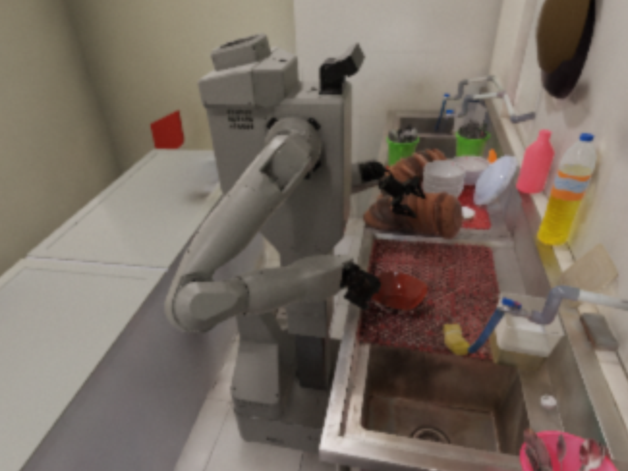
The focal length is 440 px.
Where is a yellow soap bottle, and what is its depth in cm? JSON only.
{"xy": [561, 201], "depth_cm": 125.6}
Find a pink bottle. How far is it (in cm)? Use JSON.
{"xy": [538, 159], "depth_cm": 153.6}
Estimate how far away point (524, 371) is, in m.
1.189
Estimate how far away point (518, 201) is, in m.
1.634
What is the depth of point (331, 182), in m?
1.247
